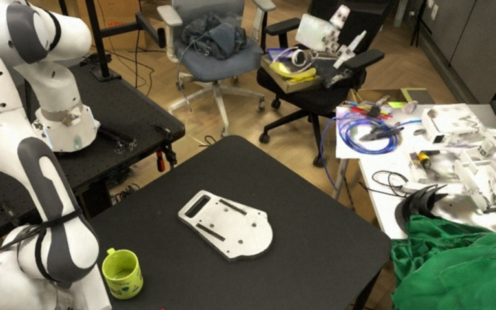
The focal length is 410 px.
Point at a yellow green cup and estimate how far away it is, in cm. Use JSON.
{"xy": [124, 272], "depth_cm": 108.4}
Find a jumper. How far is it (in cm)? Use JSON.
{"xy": [212, 42], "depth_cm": 238.2}
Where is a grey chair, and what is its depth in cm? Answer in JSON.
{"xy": [234, 65], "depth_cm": 239.1}
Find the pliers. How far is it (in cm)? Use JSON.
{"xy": [380, 135], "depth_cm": 154.5}
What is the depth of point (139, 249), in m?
1.15
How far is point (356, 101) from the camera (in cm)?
217.2
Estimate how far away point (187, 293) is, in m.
1.05
